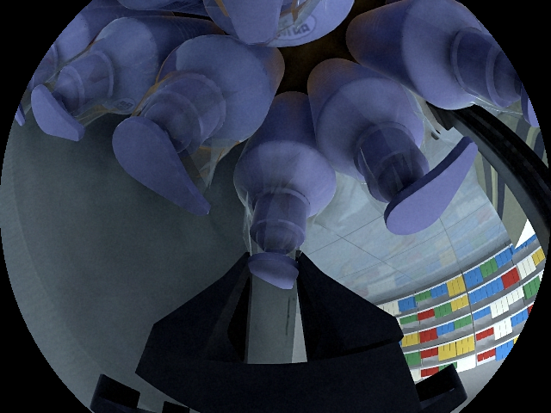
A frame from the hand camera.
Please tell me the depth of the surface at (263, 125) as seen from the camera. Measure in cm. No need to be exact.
Somewhere near 15 centimeters.
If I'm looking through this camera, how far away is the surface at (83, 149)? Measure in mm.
Estimated at 95 millimeters.
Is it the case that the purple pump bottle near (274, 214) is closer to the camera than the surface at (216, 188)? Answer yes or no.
yes
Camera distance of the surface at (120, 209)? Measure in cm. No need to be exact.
Around 10 centimeters.
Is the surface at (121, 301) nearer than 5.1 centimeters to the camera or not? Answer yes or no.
no
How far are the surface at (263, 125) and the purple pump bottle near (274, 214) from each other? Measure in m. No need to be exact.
It comes to 0.09 meters.
